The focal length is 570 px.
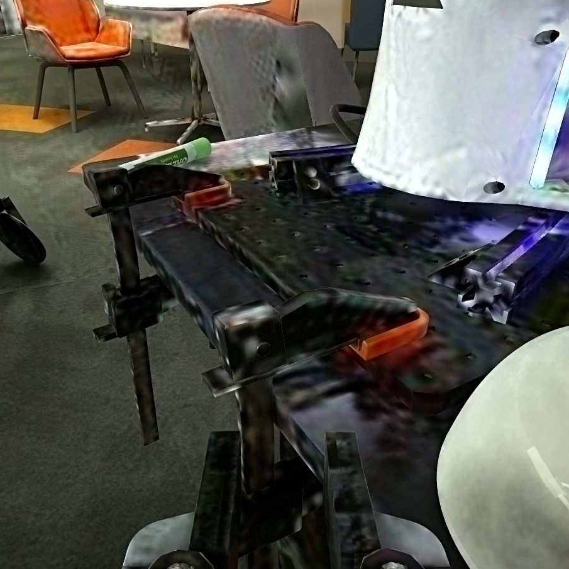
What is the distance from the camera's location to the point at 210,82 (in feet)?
5.468

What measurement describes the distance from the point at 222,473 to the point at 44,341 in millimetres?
1640

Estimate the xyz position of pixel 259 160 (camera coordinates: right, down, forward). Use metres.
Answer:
(-0.024, -0.124, 0.565)

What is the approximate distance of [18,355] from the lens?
1549 millimetres

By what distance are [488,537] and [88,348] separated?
5.057 feet

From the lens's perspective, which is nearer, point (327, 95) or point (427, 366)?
point (427, 366)

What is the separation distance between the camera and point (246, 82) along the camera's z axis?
1.522 meters

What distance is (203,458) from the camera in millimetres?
1231

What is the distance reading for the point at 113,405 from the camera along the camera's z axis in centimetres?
137.8

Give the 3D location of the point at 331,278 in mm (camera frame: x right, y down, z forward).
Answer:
(27, -3, 320)

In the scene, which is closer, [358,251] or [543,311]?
[543,311]

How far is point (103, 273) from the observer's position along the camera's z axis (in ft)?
6.430

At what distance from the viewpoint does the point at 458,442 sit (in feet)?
0.646

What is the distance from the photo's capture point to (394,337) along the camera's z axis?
0.254m

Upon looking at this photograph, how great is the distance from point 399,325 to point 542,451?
10.3cm

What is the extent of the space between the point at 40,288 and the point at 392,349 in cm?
182.9

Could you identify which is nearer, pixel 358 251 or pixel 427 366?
pixel 427 366
